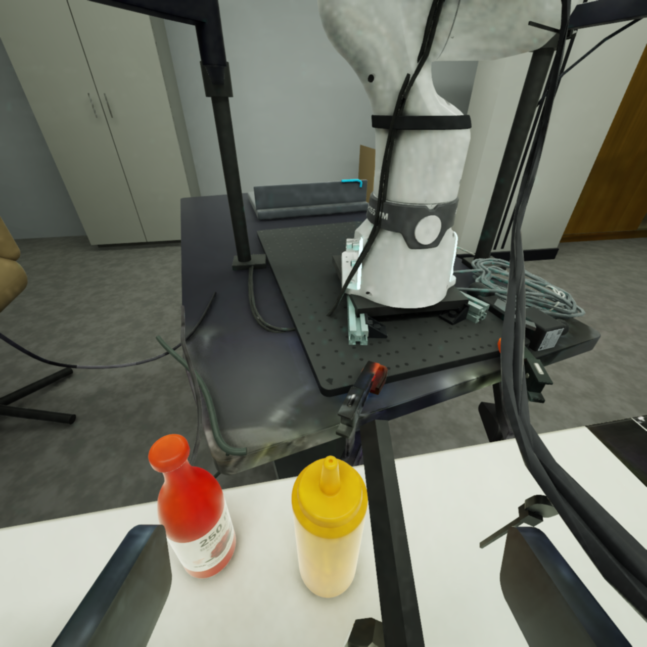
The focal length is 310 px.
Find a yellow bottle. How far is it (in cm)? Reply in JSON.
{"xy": [338, 511], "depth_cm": 13.1}
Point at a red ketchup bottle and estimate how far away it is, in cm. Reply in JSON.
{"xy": [206, 522], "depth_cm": 15.6}
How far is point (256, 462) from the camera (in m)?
0.31
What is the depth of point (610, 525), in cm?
6.7
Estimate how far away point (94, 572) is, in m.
0.19
